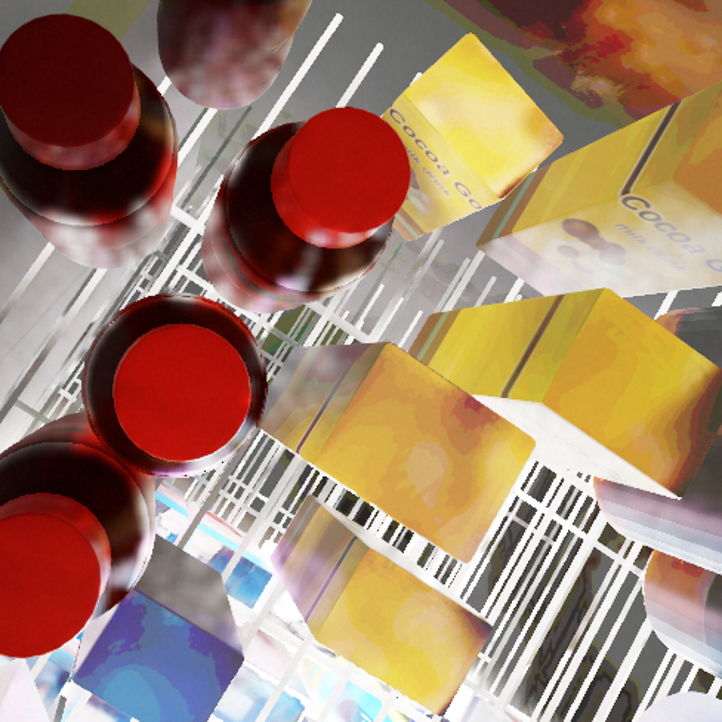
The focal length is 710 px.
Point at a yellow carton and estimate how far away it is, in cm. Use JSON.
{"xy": [693, 187], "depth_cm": 19.0}
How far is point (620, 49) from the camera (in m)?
0.242
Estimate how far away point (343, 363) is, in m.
0.199
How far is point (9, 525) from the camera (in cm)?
14.3
